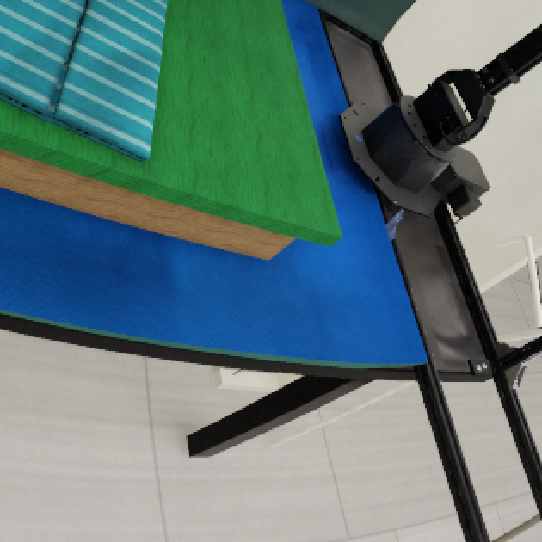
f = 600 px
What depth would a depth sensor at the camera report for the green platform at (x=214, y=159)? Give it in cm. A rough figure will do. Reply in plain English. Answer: The green platform at (x=214, y=159) is at a depth of 54 centimeters.
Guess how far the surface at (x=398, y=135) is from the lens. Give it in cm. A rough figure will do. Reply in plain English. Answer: The surface at (x=398, y=135) lies at roughly 81 centimeters from the camera.
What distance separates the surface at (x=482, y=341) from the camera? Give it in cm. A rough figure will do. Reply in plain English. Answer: The camera depth at the surface at (x=482, y=341) is 85 centimeters.
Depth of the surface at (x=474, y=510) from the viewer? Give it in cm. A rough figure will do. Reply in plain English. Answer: The surface at (x=474, y=510) sits 64 centimeters from the camera.
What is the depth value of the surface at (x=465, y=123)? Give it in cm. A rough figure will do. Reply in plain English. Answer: In camera coordinates, the surface at (x=465, y=123) has a depth of 79 centimeters.
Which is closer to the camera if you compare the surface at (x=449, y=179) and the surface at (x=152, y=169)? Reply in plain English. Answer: Of the surface at (x=449, y=179) and the surface at (x=152, y=169), the camera is closer to the surface at (x=152, y=169).
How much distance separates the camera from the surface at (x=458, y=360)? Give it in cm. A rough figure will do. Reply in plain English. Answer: The surface at (x=458, y=360) lies at roughly 80 centimeters from the camera.
